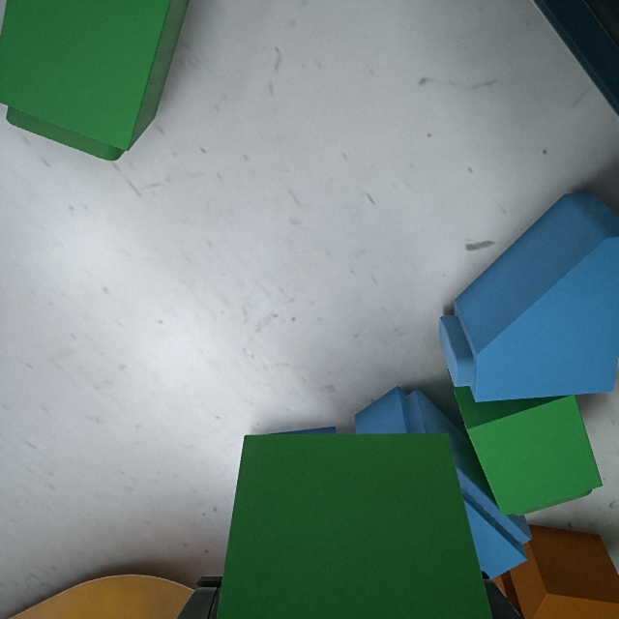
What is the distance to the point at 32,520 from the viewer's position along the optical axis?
0.258 metres

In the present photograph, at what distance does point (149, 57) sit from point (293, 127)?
4.9cm

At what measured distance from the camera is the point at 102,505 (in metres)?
0.254

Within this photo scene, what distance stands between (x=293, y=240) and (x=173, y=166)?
0.132ft

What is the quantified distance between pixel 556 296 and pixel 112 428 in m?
0.152

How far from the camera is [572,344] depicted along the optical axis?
0.182 meters

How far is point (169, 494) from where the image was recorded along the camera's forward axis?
0.252 meters

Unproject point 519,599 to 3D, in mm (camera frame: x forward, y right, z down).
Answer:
(250, 77, 106)

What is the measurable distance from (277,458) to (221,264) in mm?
113

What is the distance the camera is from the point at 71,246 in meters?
0.203

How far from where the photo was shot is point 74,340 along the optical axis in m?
0.219

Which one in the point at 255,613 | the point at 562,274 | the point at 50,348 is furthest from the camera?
the point at 50,348

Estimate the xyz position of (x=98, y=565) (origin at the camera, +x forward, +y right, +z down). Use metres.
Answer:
(0.270, -0.084, 0.102)

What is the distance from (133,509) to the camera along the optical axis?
0.255m

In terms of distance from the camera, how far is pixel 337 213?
198mm

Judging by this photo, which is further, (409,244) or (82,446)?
(82,446)

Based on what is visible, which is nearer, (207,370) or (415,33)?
(415,33)
